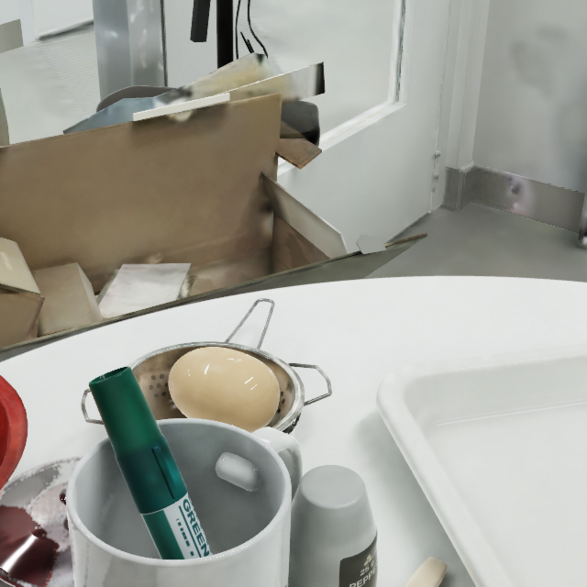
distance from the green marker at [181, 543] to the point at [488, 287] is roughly thirty-seven centimetres
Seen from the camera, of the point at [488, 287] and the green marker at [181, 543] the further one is the point at [488, 287].
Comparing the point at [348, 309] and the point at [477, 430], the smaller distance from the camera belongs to the point at [477, 430].
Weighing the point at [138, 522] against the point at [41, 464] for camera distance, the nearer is the point at [138, 522].
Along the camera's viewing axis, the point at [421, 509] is fifty-one centimetres out.
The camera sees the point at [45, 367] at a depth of sixty-one centimetres.
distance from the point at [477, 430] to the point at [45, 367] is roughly twenty-five centimetres
